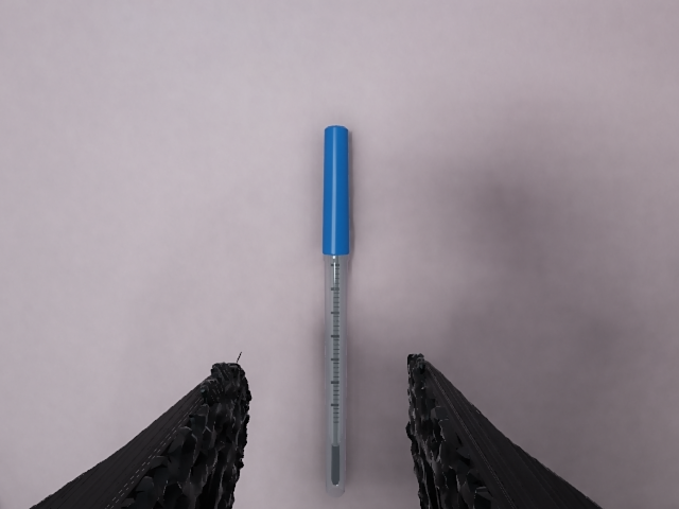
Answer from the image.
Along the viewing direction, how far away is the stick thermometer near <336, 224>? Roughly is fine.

13 cm

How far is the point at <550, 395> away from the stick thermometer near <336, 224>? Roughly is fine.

10 cm

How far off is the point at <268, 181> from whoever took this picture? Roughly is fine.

14 cm

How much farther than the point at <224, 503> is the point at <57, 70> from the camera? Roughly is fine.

6 cm

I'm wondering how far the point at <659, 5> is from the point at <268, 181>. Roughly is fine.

14 cm

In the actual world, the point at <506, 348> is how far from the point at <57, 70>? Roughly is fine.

18 cm

